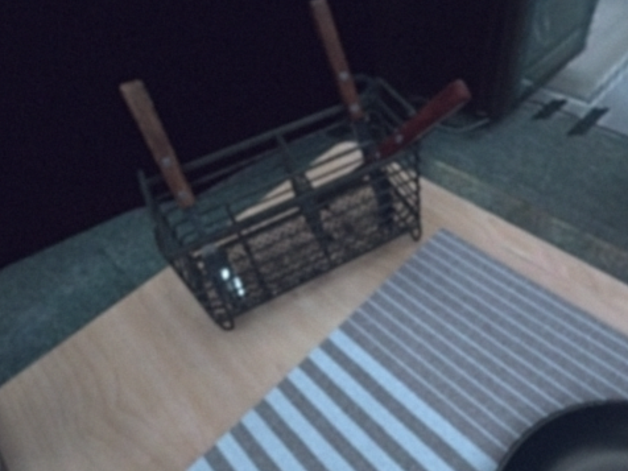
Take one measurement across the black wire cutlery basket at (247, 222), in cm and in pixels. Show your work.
Real size ≈ 20.7 cm
Edges: (165, 258), (422, 158)
Size in the image = √((422 − 165)² + (258 − 158)²) = 276 px
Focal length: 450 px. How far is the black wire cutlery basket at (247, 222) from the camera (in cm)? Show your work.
Distance from the camera = focal length × real size / size in the image = 450 × 20.7 / 276 = 33.8 cm
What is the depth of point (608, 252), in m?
1.22
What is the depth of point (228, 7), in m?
1.27
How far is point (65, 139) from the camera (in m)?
1.20
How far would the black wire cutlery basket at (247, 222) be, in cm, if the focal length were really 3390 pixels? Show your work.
Distance from the camera = focal length × real size / size in the image = 3390 × 20.7 / 276 = 254.2 cm
